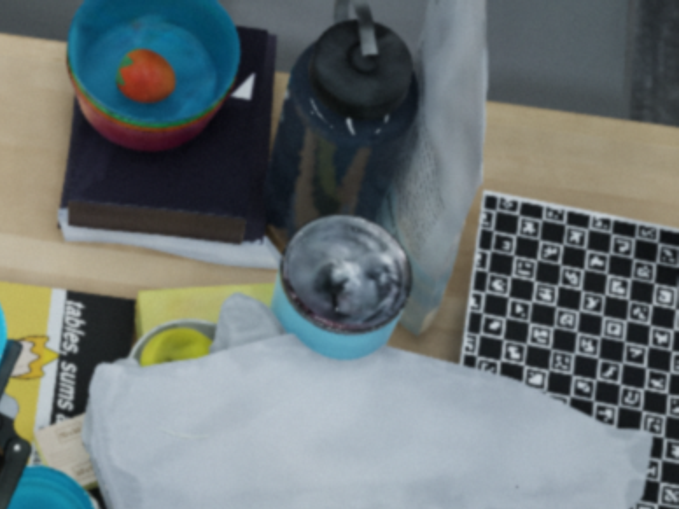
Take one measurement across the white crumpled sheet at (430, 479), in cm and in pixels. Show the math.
True span ≈ 37.2 cm
Edge pixels: (82, 442), (636, 502)
Apparent span = √((636 − 82)² + (502 − 442)²) = 557 px
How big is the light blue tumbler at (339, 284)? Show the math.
True span ≈ 9.5 cm
Edge pixels: (309, 347), (372, 220)
Apparent span = √((372 − 309)² + (347 − 220)²) = 142 px
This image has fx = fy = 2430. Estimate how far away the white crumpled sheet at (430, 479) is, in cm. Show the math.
Distance from the camera = focal length × true span / apparent span = 2430 × 37.2 / 557 = 162.3 cm
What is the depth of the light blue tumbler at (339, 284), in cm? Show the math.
Distance from the camera = focal length × true span / apparent span = 2430 × 9.5 / 142 = 162.6 cm
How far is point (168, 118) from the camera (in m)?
1.761
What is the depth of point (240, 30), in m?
1.821
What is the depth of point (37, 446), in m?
1.702
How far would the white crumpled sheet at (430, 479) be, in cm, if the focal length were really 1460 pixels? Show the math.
Distance from the camera = focal length × true span / apparent span = 1460 × 37.2 / 557 = 97.5 cm
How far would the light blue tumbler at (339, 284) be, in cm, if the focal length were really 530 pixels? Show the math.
Distance from the camera = focal length × true span / apparent span = 530 × 9.5 / 142 = 35.5 cm
